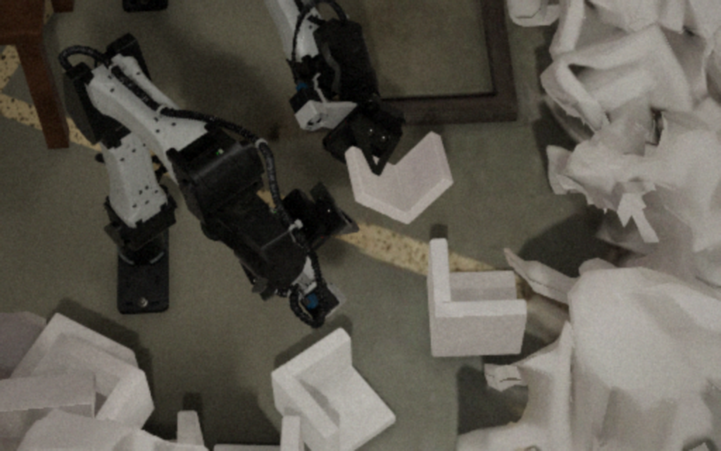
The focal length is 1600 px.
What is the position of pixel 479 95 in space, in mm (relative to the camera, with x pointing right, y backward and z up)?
(173, -2328, 190)

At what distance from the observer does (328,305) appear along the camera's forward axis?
1778 mm

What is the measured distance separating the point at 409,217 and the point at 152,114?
42.6 centimetres

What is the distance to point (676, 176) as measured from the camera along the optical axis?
214.4cm

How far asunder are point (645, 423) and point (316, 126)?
56.2 centimetres

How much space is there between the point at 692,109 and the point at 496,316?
0.442 metres

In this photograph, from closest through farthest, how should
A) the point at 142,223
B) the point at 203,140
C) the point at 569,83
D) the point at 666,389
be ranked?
the point at 203,140, the point at 666,389, the point at 142,223, the point at 569,83

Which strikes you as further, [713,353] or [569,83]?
[569,83]

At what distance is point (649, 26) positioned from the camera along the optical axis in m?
2.253

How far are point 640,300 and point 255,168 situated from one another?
1.799 ft

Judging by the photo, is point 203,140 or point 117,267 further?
point 117,267

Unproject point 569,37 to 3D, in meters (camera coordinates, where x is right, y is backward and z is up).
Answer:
(0.300, -2.293, 0.270)

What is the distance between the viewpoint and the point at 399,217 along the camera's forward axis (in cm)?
203.9

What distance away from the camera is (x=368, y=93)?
2.128 metres

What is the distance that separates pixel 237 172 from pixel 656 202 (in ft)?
2.297

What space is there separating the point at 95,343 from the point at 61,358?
71 mm

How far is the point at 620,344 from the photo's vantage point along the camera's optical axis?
196.3 cm

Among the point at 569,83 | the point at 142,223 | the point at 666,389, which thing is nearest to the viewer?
the point at 666,389

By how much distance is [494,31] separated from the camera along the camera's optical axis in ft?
7.830

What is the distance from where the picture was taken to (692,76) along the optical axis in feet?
7.328

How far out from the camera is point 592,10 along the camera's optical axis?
2293 millimetres

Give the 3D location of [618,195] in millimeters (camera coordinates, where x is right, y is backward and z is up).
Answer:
(351, -2171, 41)

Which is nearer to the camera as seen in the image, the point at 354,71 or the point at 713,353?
the point at 713,353
